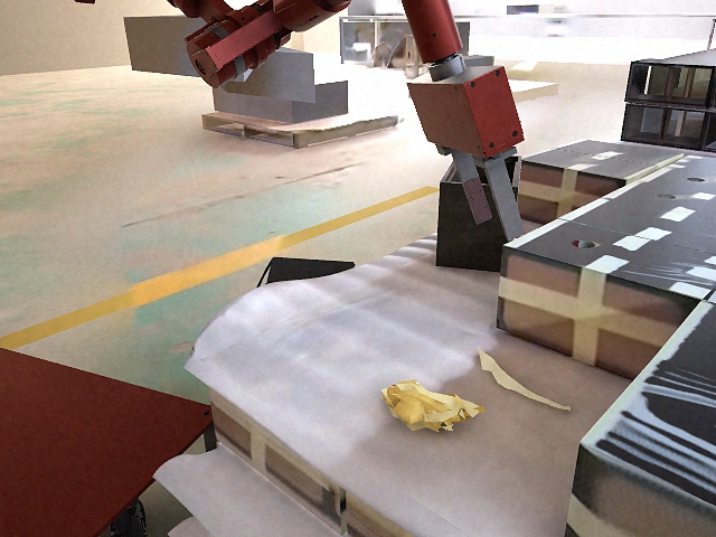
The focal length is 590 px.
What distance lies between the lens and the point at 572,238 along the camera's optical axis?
2.312 ft

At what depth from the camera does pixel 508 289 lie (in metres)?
0.70

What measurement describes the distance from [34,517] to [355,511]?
462 millimetres

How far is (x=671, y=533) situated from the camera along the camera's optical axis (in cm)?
34.3

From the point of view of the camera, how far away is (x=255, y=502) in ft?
2.04

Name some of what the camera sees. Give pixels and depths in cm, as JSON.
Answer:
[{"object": "taped box", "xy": [691, 205], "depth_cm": 82.9}, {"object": "crumpled yellow wad", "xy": [417, 411], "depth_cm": 54.8}]

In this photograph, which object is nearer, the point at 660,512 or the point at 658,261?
the point at 660,512

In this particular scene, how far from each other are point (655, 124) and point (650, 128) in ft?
0.12

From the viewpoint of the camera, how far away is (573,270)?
632 mm

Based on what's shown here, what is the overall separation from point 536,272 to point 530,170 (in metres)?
0.46

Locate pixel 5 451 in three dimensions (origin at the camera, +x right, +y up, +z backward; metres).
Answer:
(-0.515, -0.267, -0.867)

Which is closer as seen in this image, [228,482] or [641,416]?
[641,416]

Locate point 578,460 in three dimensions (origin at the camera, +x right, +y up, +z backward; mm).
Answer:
(139, -121, -374)

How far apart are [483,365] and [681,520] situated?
31.7cm

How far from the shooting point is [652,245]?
68.3 cm

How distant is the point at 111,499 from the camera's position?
0.78 metres

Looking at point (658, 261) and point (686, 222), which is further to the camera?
point (686, 222)

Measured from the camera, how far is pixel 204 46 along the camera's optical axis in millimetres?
712
